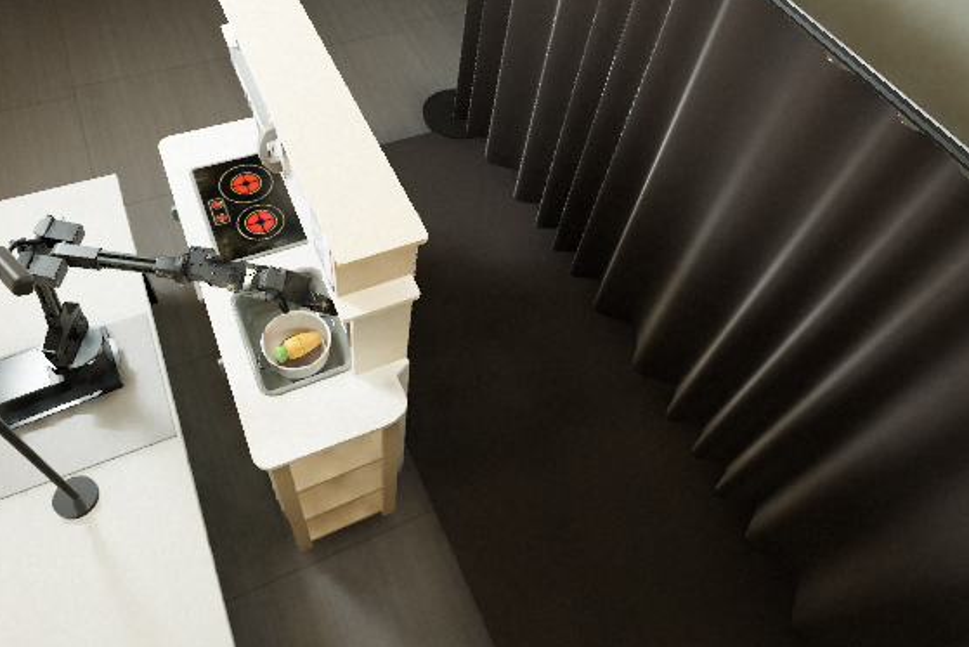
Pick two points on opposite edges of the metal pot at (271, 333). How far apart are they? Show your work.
True size ≈ 12.8 cm
Opposite edges: (288, 378), (302, 310)
Apparent size = sqrt((302 - 288)^2 + (378 - 310)^2) = 69 px
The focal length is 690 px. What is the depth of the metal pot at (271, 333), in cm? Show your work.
Depth = focal length * true size / apparent size = 690 * 12.8 / 69 = 128.0 cm
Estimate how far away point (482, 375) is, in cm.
184.2
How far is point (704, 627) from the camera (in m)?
1.52
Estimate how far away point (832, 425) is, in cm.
133.5
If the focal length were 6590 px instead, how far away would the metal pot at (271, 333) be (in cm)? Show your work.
Depth = focal length * true size / apparent size = 6590 * 12.8 / 69 = 1222.5 cm
